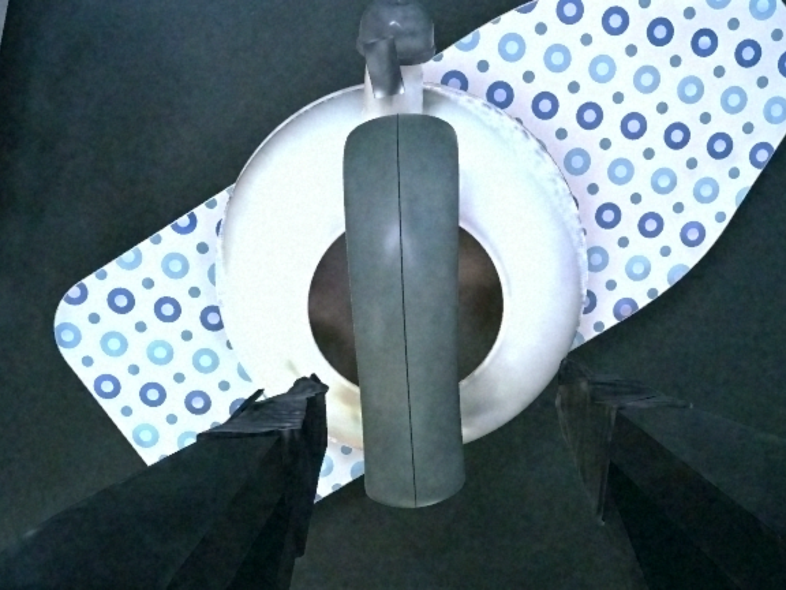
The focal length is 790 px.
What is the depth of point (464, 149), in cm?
21.8
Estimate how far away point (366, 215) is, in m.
0.161
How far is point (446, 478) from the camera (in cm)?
18.3
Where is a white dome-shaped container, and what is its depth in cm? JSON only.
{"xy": [369, 212], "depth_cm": 16.1}
